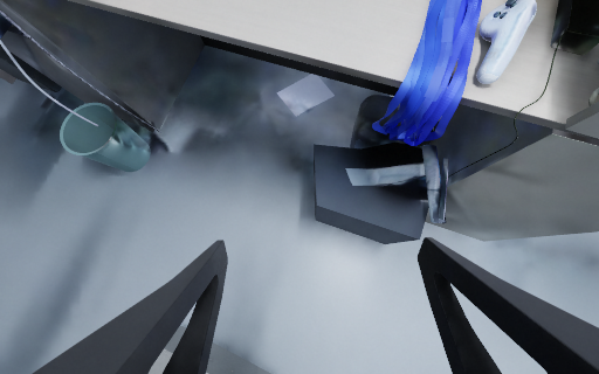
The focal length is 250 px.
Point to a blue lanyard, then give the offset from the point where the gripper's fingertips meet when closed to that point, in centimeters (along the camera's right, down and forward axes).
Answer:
(462, 39), offset (24.4, -26.0, 28.0)

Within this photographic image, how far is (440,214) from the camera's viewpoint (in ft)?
2.11

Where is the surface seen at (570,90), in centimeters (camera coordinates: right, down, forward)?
(40.1, -14.3, 37.7)

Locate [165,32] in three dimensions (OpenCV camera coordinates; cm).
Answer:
(-57.3, -66.3, 109.0)

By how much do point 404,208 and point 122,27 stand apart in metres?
1.14

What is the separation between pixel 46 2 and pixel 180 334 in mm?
1065

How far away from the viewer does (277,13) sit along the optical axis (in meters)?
0.44

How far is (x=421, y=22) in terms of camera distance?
0.42m

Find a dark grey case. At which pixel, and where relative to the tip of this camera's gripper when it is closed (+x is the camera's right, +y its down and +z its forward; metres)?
(369, 192), offset (0.195, -0.013, 0.636)

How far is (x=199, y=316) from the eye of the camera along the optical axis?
100 millimetres

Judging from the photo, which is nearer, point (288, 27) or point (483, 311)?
point (483, 311)

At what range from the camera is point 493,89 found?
1.259 ft

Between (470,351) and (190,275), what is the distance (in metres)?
0.10

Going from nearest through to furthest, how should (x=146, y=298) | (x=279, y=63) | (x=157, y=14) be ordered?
(x=146, y=298), (x=157, y=14), (x=279, y=63)

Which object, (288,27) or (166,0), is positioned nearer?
(288,27)

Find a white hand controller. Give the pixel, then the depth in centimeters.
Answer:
[507, 25], 36.0 centimeters

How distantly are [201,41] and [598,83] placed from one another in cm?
147.2

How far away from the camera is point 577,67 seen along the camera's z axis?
38.7cm

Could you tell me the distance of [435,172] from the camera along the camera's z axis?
27.33 inches

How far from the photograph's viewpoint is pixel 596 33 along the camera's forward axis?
14.22 inches
